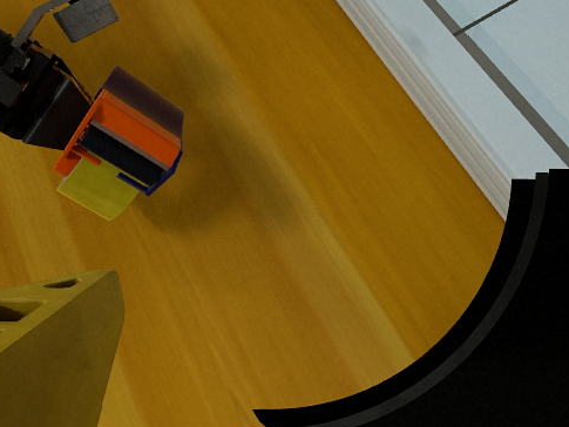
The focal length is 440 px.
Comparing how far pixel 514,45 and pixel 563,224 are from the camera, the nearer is pixel 563,224.
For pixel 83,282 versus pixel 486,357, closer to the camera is pixel 486,357.
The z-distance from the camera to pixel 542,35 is 11.0 in.
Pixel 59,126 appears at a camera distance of 13.1 in.
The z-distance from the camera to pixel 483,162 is 10.7 in.
